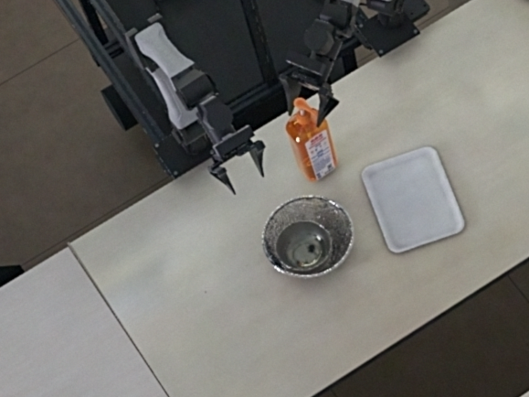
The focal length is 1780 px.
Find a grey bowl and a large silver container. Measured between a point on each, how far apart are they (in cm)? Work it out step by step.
Grey bowl: at (297, 254), depth: about 424.7 cm
Large silver container: at (346, 222), depth: about 425.1 cm
Offset across the image: about 14.0 cm
Depth offset = 425.1 - 424.7 = 0.4 cm
Straight-line distance = sqrt(offset across the image^2 + depth offset^2) = sqrt(14.0^2 + 0.4^2) = 14.0 cm
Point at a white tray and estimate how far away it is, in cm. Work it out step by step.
Pixel: (417, 204)
Opposite edges: (375, 213), (449, 185)
Apparent size = sqrt((449 - 375)^2 + (213 - 185)^2) = 79 px
Physical size: about 19.2 cm
Distance from the camera = focal length * physical size / apparent size = 1780 * 19.2 / 79 = 432.6 cm
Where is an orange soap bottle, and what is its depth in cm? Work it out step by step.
Pixel: (320, 155)
Opposite edges: (290, 144), (329, 132)
Apparent size = sqrt((329 - 290)^2 + (144 - 132)^2) = 41 px
Physical size: about 10.1 cm
Distance from the camera = focal length * physical size / apparent size = 1780 * 10.1 / 41 = 438.5 cm
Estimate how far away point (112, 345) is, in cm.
422.9
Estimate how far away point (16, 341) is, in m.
4.252
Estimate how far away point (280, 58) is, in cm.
453.2
